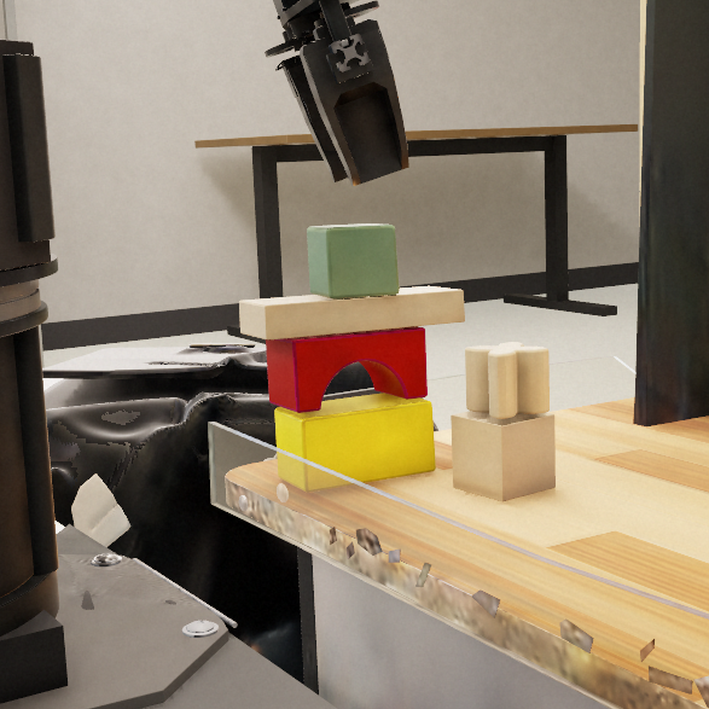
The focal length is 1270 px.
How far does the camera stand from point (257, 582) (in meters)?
0.722

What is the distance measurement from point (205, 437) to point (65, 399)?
0.184 m

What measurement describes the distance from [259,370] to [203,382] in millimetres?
137

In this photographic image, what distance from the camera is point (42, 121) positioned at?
26.6 cm

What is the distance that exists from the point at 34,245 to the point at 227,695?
0.350 ft

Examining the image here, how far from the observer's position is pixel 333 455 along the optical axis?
1.665 feet

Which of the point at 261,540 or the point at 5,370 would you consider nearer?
the point at 5,370

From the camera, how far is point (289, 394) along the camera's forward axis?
50.6cm

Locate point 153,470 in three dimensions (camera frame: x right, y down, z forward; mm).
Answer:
(-106, 61, 669)

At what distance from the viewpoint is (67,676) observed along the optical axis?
0.920ft

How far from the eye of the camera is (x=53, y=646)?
278 millimetres

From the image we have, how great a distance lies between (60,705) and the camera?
271 mm

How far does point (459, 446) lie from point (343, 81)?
6.13 inches

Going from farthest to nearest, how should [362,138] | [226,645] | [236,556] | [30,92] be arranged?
1. [236,556]
2. [362,138]
3. [226,645]
4. [30,92]

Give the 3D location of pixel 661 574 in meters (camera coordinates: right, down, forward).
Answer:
(0.096, 0.069, 0.396)

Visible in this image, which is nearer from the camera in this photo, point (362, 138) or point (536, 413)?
point (362, 138)

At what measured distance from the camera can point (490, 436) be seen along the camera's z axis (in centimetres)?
48.3
